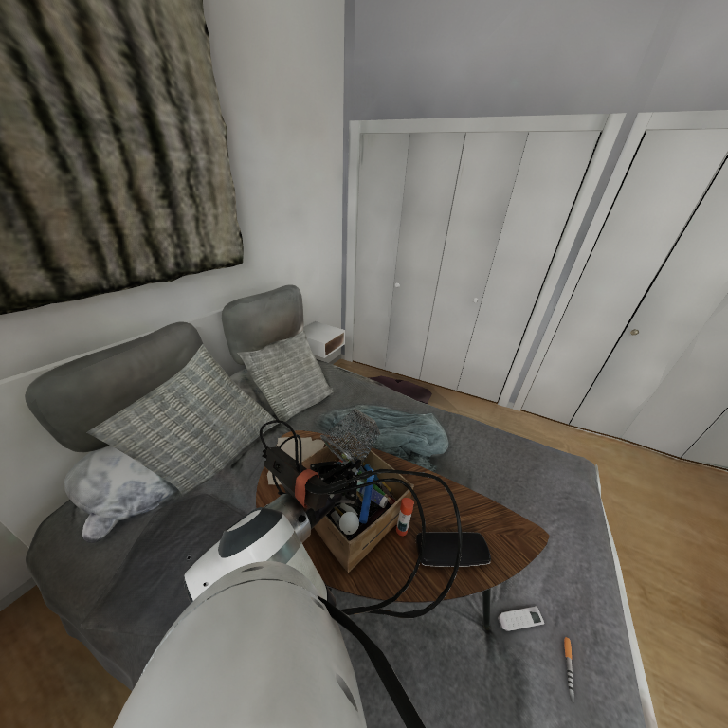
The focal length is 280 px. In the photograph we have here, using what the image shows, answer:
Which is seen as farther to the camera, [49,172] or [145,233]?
[145,233]

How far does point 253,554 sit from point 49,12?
62.25 inches

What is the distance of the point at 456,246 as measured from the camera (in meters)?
2.137

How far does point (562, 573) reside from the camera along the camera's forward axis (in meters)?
1.033

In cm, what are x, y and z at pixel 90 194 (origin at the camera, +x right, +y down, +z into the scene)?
(-99.0, -61.3, 102.8)

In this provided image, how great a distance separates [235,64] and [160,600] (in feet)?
7.223

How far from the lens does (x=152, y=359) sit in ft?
3.893

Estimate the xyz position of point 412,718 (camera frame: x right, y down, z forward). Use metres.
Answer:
(0.020, 0.144, 0.115)

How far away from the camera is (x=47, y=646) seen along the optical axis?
1.123 m

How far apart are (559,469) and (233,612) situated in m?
1.730

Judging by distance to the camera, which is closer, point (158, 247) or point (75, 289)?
point (75, 289)

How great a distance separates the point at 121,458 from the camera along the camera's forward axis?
1167 millimetres

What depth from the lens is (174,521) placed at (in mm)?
1075

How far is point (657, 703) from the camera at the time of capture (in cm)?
107.6

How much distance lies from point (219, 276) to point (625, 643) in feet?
7.382

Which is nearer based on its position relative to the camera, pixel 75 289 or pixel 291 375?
pixel 75 289

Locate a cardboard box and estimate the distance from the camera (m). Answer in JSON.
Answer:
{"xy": [353, 557], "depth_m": 0.576}

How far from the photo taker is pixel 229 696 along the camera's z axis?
0.093 metres
